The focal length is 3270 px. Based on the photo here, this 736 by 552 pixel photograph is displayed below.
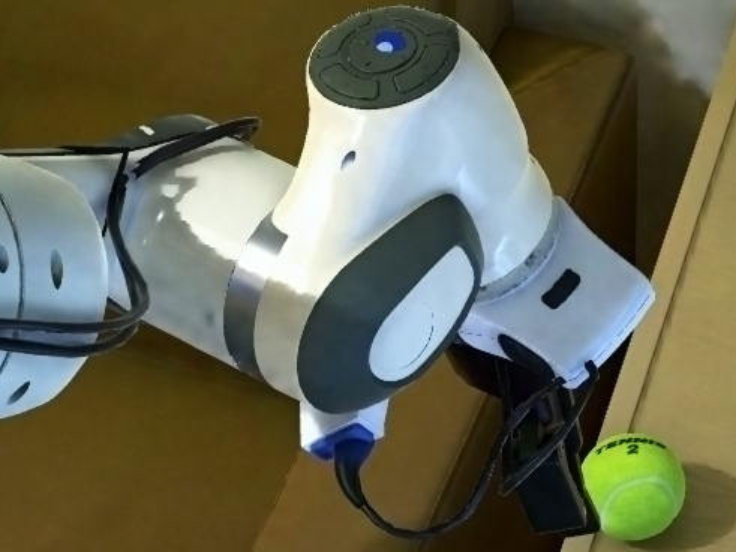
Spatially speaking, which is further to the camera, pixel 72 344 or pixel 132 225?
pixel 132 225

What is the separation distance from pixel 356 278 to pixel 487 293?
0.116 metres

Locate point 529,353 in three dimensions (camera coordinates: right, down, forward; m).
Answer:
(0.076, 0.036, 1.531)

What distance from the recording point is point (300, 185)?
1454 mm

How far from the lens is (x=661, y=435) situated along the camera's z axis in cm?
210.4

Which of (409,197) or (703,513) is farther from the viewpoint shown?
(703,513)

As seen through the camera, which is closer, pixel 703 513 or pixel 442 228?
pixel 442 228

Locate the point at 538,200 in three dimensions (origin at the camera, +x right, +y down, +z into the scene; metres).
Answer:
(0.080, -0.036, 1.533)

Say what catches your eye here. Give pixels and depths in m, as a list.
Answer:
- tennis ball (630, 501): 2.005 m

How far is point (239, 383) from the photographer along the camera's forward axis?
8.315 ft

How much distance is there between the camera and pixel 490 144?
4.840 feet

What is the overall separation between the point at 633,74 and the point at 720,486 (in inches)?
16.86

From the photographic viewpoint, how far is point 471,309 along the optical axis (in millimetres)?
1539

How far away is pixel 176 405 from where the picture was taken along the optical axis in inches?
98.72

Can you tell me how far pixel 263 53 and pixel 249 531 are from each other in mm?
360

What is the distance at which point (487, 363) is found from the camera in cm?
159.5

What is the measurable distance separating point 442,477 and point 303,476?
0.300 ft

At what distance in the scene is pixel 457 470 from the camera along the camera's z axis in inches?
84.77
